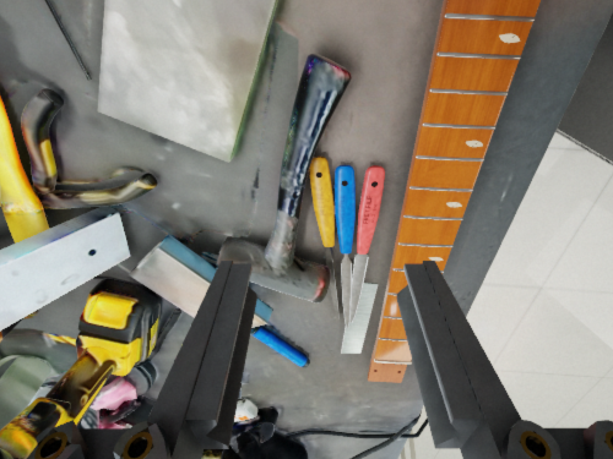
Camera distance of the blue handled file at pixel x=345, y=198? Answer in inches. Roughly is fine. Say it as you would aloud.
ten inches

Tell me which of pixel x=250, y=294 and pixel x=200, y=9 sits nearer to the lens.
pixel x=250, y=294

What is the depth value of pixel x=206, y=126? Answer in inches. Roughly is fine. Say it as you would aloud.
nine inches

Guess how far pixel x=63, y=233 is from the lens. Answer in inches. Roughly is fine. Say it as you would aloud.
ten inches

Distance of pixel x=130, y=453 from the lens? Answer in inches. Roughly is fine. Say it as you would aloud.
three inches

